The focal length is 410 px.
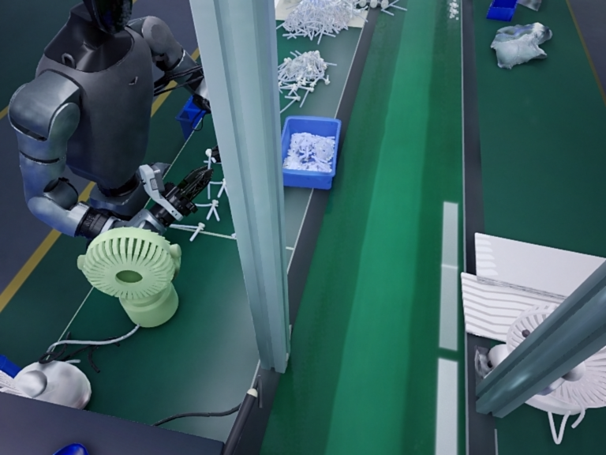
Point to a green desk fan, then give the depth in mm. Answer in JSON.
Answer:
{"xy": [138, 271], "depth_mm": 628}

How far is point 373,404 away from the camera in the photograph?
656mm

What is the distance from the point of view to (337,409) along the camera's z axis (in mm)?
651

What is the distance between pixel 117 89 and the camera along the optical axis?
2.316 feet

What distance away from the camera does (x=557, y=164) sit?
1.02 meters

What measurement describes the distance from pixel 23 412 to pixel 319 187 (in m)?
0.68

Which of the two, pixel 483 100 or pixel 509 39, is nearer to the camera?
pixel 483 100

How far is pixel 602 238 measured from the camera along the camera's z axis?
0.88m

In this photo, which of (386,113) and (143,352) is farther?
(386,113)

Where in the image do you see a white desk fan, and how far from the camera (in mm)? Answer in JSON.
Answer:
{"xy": [72, 394], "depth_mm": 632}

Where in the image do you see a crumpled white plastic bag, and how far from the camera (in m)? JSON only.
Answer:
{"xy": [507, 46], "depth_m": 1.289}

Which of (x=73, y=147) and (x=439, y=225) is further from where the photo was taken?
(x=439, y=225)

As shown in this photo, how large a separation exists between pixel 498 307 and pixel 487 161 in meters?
0.41

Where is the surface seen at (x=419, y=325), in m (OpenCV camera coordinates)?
(0.211, 0.177, 0.741)

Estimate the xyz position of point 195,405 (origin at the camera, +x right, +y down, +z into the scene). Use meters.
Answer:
(-0.171, 0.283, 0.651)

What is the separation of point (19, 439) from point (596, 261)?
969 mm

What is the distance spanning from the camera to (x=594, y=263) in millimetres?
816

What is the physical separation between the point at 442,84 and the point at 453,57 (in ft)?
0.56

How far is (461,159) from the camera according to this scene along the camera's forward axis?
1021 mm

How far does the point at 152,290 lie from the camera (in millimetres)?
667
